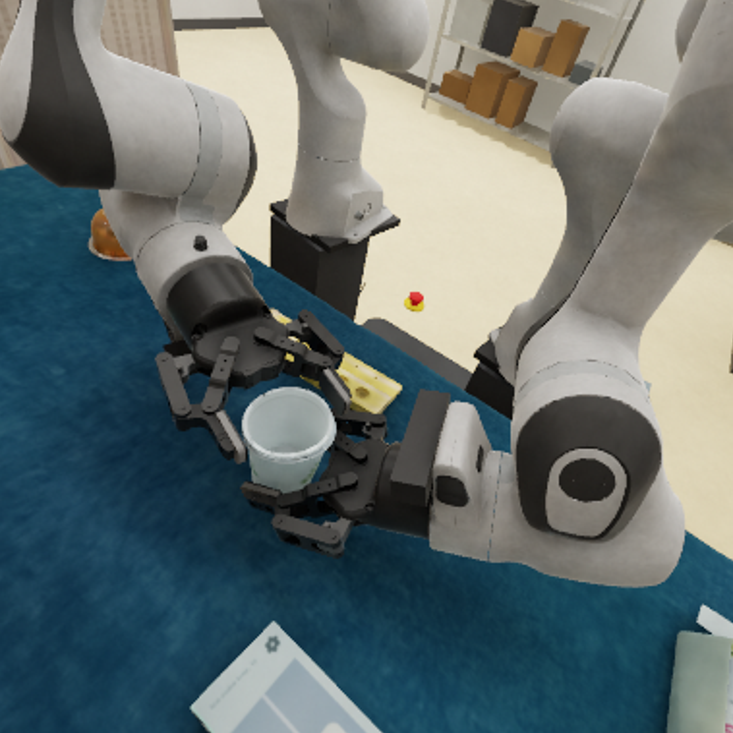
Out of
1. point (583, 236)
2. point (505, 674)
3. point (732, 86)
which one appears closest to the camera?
point (732, 86)

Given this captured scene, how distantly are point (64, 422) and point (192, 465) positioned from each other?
0.149 metres

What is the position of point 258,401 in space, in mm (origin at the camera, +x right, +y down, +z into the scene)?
(-89, 29, 392)

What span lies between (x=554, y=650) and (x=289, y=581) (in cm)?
27.1

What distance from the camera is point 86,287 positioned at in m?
0.687

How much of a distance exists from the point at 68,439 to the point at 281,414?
26.4 cm

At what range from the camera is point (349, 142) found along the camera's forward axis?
29.91 inches

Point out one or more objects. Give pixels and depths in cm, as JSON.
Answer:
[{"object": "white cup", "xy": [287, 420], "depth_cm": 42.9}]

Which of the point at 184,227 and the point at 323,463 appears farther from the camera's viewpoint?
the point at 323,463

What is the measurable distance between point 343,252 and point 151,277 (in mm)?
538

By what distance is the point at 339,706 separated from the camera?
0.336 m

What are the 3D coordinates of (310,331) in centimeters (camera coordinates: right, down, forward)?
(-4.9, -3.2, 42.3)

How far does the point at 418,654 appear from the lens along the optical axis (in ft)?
1.383

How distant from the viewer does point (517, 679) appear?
0.417m

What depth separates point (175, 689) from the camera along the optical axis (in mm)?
384

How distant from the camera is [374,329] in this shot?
1481 mm

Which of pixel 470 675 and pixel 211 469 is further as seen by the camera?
pixel 211 469

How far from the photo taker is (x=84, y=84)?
1.048ft
